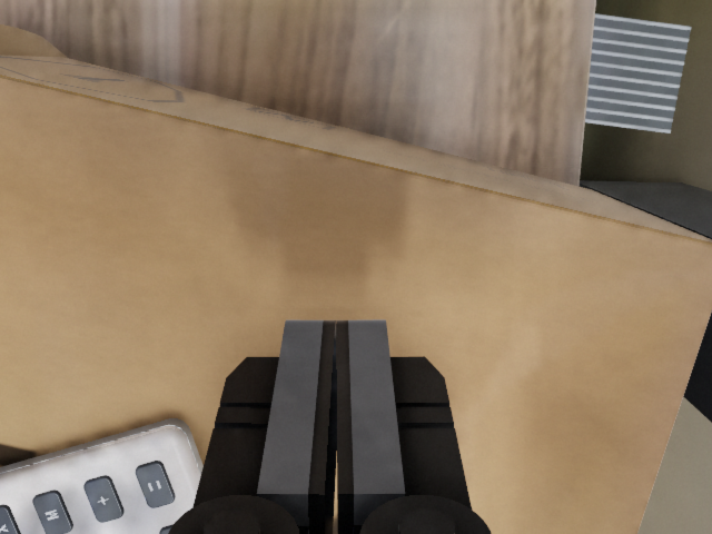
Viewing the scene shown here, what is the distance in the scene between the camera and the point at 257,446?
0.10 metres

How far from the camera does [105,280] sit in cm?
14.6

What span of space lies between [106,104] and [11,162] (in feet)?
0.06

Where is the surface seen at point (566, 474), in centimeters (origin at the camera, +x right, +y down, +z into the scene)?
(3.8, 3.7, 15.6)

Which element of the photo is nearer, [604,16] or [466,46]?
[466,46]

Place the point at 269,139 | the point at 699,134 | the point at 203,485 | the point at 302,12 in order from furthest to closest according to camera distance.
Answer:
the point at 699,134 > the point at 302,12 > the point at 269,139 > the point at 203,485

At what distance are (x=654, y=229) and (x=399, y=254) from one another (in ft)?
0.14

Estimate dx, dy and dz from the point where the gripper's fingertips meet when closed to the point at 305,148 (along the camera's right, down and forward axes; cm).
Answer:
(-0.6, -3.8, 2.8)

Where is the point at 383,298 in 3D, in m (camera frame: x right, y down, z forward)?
(0.005, 0.005, 0.148)

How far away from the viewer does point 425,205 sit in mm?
146

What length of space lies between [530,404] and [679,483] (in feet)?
3.77

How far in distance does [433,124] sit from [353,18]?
1.36 inches

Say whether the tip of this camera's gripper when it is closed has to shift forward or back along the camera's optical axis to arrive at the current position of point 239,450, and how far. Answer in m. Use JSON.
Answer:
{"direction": "back", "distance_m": 0.019}

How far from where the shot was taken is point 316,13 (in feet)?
0.73

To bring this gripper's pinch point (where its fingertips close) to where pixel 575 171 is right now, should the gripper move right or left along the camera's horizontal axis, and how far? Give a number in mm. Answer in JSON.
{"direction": "right", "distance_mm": 62}

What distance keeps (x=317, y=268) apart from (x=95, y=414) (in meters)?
0.05

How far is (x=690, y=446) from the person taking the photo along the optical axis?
1.18 meters

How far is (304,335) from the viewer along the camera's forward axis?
11.1cm

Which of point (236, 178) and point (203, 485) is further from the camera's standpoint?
point (236, 178)

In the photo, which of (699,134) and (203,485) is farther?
(699,134)

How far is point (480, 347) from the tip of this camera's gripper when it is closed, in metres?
0.04

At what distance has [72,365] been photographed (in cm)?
14.9

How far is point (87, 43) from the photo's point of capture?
225 millimetres

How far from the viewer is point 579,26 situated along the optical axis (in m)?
0.23

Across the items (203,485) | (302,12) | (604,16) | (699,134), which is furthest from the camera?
(699,134)

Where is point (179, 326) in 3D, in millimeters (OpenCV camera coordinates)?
(-30, 10, 148)

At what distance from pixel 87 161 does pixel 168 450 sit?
50 millimetres
